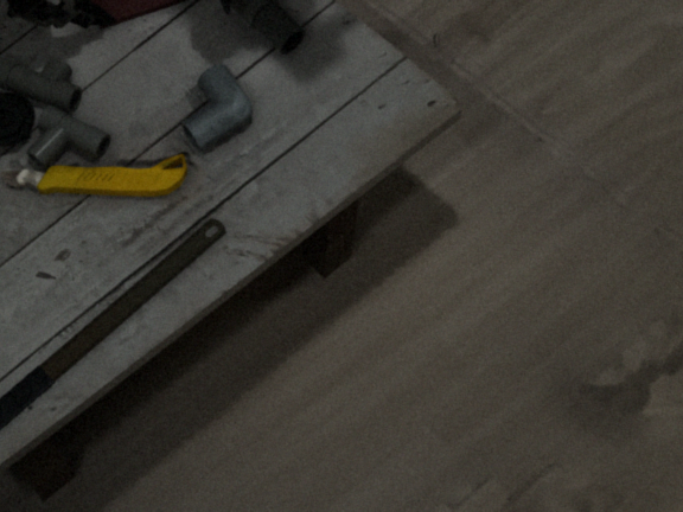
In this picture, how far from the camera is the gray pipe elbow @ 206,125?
I'd estimate 39.1 inches.
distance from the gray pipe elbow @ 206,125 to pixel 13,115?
Just about 6.3 inches.
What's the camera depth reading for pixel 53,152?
Somewhere near 39.0 inches.
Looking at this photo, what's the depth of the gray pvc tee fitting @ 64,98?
39.4 inches or so.
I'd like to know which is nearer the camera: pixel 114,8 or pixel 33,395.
Closer: pixel 33,395
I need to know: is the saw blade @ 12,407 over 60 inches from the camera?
No.
